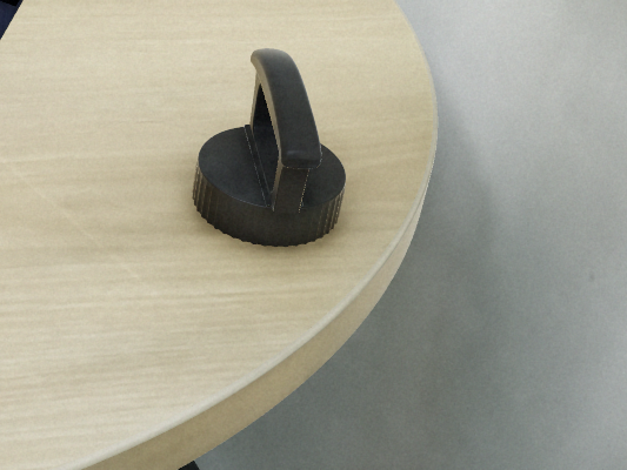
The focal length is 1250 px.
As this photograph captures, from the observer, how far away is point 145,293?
20.32 inches

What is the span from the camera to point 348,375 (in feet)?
3.299

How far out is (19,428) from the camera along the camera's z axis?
0.445 m

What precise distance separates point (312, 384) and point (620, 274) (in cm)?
41.8

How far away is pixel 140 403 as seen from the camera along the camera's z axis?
0.465 metres

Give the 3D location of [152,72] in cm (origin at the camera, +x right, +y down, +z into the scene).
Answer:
(-8.5, -8.6, 66.3)

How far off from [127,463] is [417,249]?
456 mm

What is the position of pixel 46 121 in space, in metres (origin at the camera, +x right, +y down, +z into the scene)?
(-0.129, -0.055, 0.608)

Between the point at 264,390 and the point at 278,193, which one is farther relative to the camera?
the point at 278,193

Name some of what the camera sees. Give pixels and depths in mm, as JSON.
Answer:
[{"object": "black bottle cap", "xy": [293, 195], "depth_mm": 536}]

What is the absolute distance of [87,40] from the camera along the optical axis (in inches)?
26.72

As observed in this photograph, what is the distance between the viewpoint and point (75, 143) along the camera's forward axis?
1.956 feet

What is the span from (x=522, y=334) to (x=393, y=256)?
0.789 feet

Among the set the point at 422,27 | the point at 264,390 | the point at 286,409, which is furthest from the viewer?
the point at 286,409

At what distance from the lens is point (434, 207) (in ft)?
2.793

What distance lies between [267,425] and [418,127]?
0.565 m

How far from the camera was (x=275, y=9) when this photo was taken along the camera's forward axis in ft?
2.448

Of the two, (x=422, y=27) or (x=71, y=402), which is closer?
(x=71, y=402)
